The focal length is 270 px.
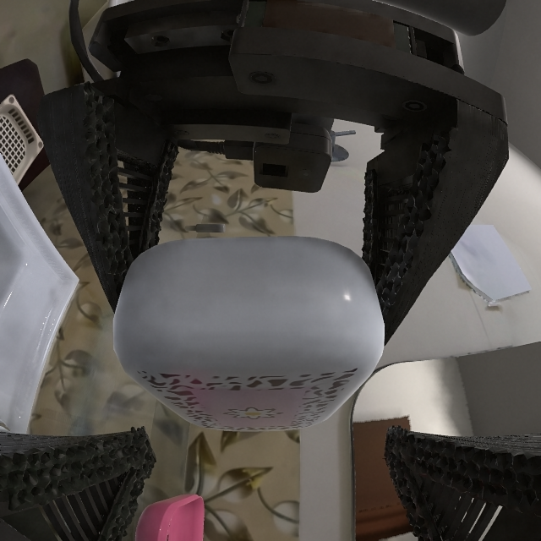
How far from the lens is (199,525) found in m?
0.17

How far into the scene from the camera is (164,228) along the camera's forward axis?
1.468ft

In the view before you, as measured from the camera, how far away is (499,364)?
27.6 centimetres

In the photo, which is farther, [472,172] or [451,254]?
[451,254]

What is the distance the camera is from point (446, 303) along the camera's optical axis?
0.35m

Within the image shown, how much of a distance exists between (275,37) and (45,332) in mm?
421

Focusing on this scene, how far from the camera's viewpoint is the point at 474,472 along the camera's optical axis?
0.04m

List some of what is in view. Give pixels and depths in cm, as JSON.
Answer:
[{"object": "white soap case lid", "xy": [316, 348], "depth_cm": 5.2}]

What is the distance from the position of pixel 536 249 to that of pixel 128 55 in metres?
0.82

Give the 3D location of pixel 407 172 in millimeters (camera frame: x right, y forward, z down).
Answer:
(40, 68, -28)

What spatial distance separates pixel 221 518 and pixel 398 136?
319 mm

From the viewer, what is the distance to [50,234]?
17.55 inches

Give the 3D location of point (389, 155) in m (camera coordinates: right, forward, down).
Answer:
(0.042, 0.082, -0.040)

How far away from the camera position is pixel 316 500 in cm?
19.5

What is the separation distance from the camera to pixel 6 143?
34.1cm

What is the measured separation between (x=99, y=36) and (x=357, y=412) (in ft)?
1.10

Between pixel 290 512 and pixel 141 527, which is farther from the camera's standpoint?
pixel 290 512
